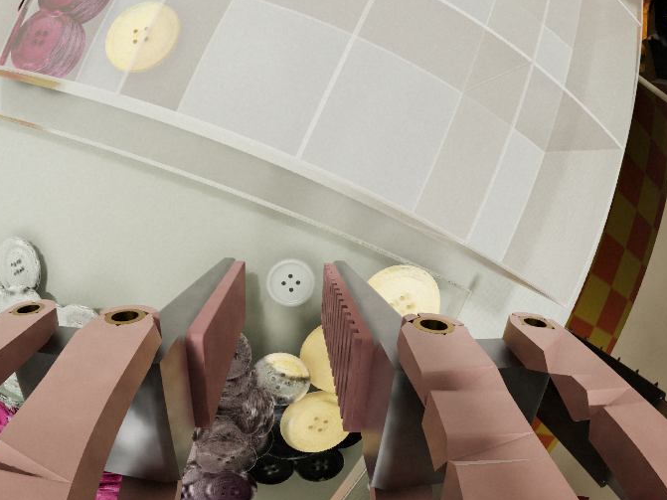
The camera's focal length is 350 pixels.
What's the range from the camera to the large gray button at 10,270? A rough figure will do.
It's 11 centimetres away.
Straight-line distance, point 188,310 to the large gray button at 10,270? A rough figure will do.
Approximately 12 centimetres.
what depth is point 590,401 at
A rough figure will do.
Somewhere near 3 centimetres.
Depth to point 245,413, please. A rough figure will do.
It's about 12 centimetres away.
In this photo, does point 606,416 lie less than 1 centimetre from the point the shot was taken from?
No.
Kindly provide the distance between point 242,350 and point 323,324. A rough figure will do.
Estimated: 3 centimetres.
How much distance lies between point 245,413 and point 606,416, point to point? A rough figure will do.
It comes to 12 centimetres.
